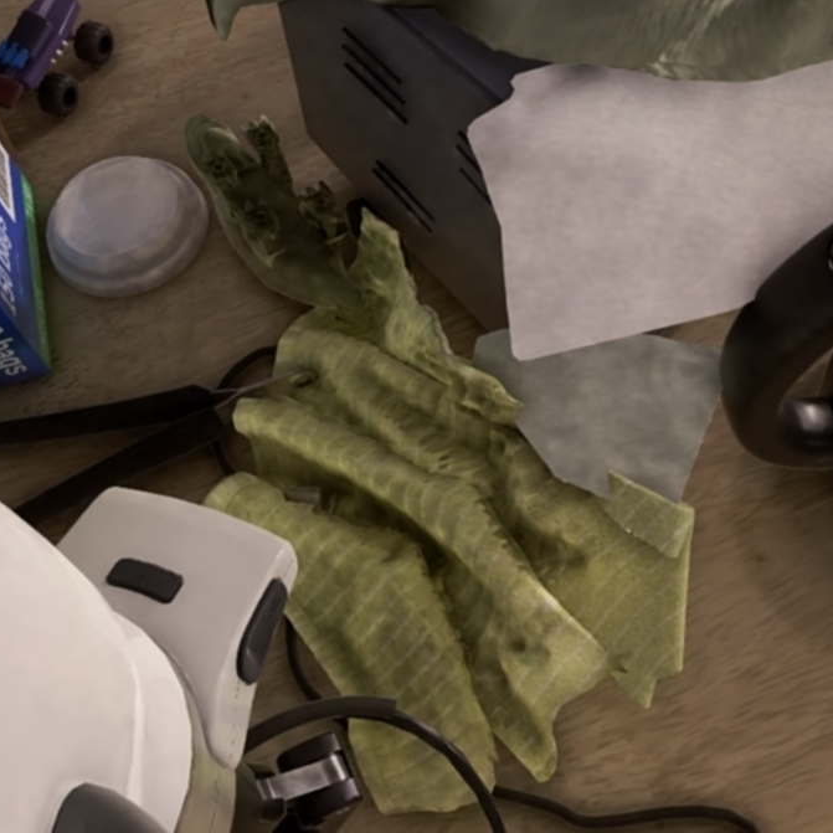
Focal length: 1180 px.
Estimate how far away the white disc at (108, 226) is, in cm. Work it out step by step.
Real size ≈ 9.0 cm
Edge pixels: (47, 226), (207, 226)
Apparent size = 207 − 47 = 160 px
Depth = focal length × real size / apparent size = 1180 × 9.0 / 160 = 66.4 cm
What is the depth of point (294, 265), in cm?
60.1
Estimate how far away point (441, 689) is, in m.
0.493
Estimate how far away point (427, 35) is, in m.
0.445
